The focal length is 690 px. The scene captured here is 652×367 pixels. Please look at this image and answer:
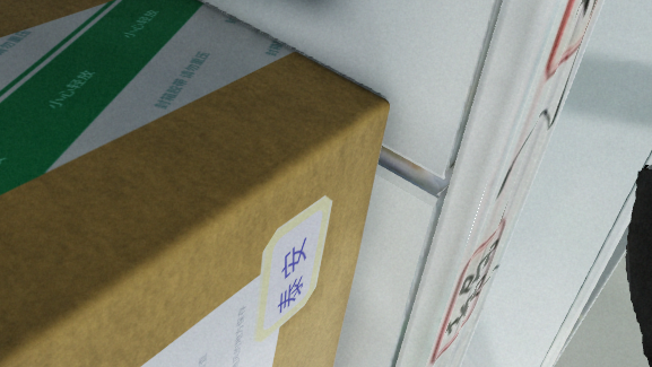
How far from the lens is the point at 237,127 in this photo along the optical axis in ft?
0.478

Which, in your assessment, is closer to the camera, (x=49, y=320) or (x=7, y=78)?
(x=49, y=320)

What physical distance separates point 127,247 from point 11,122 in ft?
0.139

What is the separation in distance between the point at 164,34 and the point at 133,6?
0.66 inches

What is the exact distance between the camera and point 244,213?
131mm

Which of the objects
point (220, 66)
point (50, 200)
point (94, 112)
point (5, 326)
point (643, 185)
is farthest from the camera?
point (220, 66)

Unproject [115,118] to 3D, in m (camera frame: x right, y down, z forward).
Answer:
(-0.044, -0.014, 0.143)

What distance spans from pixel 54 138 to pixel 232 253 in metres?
0.042

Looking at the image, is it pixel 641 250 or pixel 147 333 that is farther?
pixel 147 333

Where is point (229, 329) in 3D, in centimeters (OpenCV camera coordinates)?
(-2.1, 3.2, 15.0)

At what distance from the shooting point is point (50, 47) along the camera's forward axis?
0.160 metres

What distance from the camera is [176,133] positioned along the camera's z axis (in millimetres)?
141

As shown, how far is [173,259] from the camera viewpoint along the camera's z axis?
11.9 cm

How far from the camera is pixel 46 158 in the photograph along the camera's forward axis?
0.428 feet

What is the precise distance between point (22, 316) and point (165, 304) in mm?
26

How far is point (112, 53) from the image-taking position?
0.529ft

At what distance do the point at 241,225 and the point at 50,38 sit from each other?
7.2 centimetres

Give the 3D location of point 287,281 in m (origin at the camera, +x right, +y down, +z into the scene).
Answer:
(-0.009, 0.023, 0.163)

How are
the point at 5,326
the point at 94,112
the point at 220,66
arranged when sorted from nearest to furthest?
the point at 5,326 < the point at 94,112 < the point at 220,66

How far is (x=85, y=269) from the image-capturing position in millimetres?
112

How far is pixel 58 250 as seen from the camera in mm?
114

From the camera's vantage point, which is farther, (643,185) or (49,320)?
(49,320)

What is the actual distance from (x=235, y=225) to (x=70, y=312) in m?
0.035
